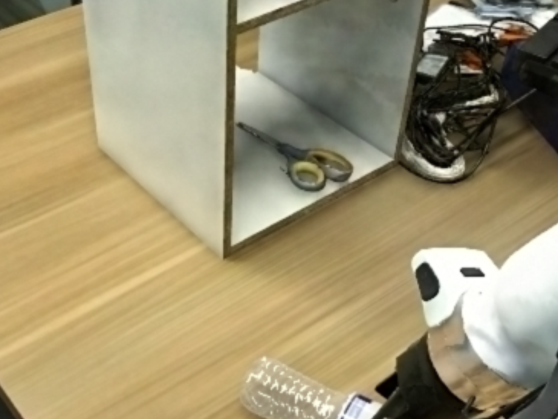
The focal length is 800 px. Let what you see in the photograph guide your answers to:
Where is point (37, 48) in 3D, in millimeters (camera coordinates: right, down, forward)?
(-414, -277, 1341)

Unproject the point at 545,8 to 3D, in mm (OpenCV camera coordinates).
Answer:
(487, -370, 1523)

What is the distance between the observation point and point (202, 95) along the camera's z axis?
2.819 ft

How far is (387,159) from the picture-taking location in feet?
3.689

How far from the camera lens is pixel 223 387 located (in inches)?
32.88

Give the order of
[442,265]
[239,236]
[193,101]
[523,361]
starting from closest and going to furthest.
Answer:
1. [523,361]
2. [442,265]
3. [193,101]
4. [239,236]

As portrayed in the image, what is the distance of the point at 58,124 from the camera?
46.27 inches

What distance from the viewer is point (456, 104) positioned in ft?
4.073

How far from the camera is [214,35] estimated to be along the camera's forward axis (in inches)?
31.31

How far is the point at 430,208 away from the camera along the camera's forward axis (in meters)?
1.076

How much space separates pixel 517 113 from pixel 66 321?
0.758 m

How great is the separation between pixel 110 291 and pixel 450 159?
0.493 m

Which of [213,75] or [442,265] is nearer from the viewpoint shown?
[442,265]

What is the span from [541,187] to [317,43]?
1.201ft

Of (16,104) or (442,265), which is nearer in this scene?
(442,265)

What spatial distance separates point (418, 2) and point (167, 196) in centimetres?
39.0

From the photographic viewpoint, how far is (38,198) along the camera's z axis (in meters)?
1.046

